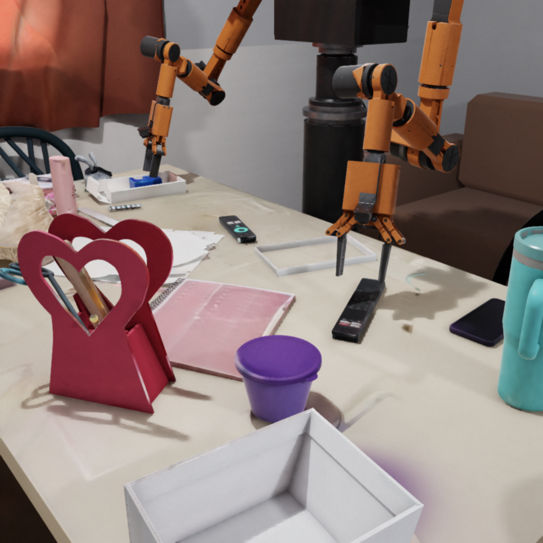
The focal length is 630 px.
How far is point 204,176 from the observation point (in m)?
2.646

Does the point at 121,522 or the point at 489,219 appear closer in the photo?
the point at 121,522

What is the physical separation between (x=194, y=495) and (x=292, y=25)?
3.955ft

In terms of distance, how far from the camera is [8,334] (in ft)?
3.358

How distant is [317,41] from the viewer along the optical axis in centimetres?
145.6

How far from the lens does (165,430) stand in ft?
2.613

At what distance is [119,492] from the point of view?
0.695m

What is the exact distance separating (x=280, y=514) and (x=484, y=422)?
31.2 cm

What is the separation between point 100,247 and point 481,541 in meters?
0.526

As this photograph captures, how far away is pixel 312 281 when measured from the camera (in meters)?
1.217

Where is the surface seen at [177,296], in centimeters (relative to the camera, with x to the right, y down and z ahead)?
(-17.0, 4.4, 113.3)

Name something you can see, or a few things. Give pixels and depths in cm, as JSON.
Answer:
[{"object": "long black remote", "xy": [351, 313], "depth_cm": 106.0}, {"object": "red heart holder", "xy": [128, 382], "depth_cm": 81.7}, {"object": "chair", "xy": [56, 143], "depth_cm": 208.7}]

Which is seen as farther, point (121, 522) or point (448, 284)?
point (448, 284)

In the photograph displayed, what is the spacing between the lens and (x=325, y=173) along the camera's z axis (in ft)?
5.176

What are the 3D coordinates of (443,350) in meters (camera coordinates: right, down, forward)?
(0.267, 0.123, 0.978)

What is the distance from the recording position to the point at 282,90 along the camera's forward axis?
2.764 meters

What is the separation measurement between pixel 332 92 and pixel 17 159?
118.7 cm

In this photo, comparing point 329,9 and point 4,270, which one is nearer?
point 4,270
